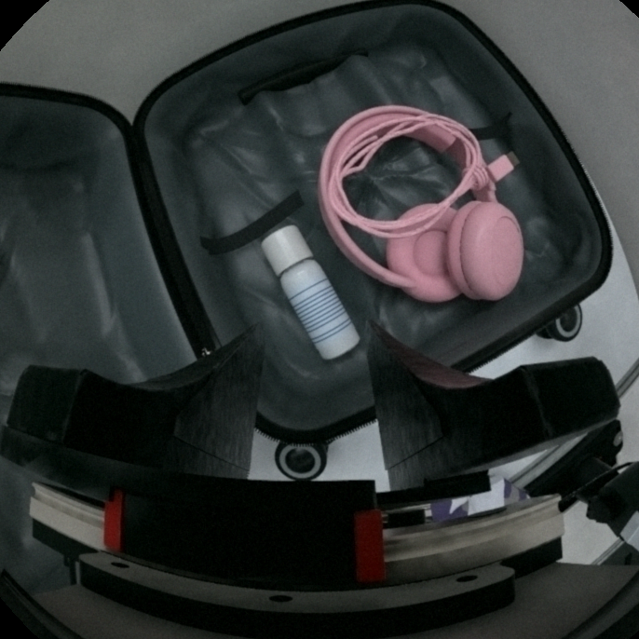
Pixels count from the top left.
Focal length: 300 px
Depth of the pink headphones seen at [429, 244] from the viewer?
25.1 cm.
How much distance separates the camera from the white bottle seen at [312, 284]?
26.4 cm.
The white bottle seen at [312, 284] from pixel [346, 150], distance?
12.3 cm.
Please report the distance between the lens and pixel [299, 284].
26.3 cm.
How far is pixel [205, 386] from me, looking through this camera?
7.6 cm.
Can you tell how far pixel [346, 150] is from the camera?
22.6 cm.
